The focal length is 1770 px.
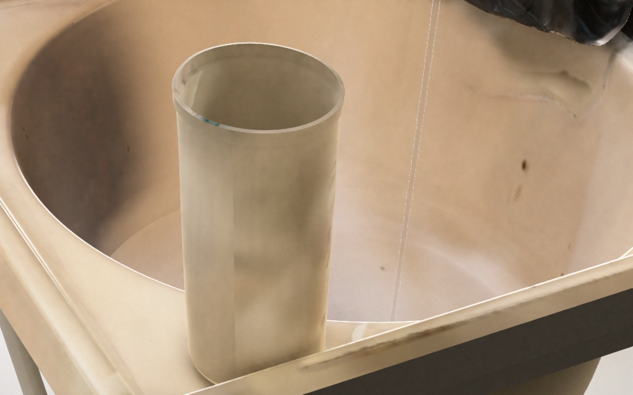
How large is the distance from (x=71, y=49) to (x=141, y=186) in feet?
0.491

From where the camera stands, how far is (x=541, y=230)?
1412mm

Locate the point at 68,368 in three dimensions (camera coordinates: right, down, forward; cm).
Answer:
(-13.8, 9.5, 98.8)

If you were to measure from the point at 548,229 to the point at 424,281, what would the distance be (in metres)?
0.110

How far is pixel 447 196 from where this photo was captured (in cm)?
147.2

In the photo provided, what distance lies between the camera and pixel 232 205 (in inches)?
35.68

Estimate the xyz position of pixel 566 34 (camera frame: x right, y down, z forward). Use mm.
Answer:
(187, -123, 1326)

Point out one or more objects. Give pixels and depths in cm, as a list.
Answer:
- tall plastic container [238,319]: 95.0 cm

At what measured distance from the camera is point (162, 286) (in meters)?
1.061

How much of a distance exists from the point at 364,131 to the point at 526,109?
5.75 inches

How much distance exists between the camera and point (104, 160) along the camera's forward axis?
1376mm

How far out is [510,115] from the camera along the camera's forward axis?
4.654ft

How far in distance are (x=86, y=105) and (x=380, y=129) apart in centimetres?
26.1

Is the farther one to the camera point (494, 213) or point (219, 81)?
point (494, 213)

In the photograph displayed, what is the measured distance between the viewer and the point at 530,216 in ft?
4.665

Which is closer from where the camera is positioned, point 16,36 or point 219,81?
point 219,81

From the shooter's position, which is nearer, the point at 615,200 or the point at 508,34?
the point at 615,200

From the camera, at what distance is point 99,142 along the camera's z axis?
1368mm
